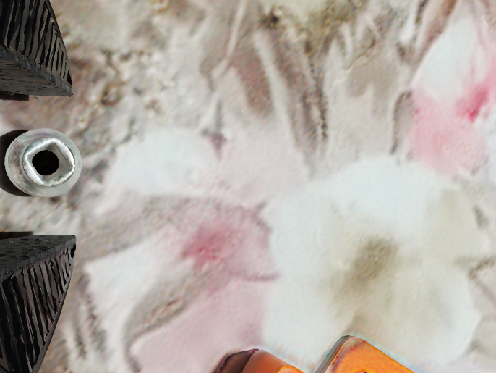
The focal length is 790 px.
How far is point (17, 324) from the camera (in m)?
0.150
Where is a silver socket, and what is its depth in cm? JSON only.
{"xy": [30, 177], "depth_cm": 18.9}
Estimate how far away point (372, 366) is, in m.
0.255
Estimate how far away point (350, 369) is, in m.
0.251
